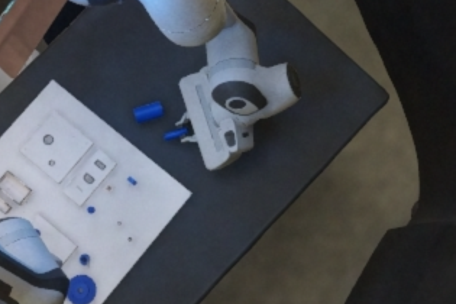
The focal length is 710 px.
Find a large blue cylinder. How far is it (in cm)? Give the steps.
Position in the image: (157, 112)
Edges: (134, 116), (162, 108)
Size in pixels = √((162 − 134)² + (116 − 108)²) = 29 px
Actual size ≈ 5.9 cm
Distance = focal length × actual size / size in pixels = 710 × 5.9 / 29 = 144.4 cm
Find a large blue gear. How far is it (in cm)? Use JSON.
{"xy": [76, 287], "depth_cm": 141.2}
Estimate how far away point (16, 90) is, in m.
1.502
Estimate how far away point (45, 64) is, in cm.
151.6
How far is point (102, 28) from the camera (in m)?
1.536
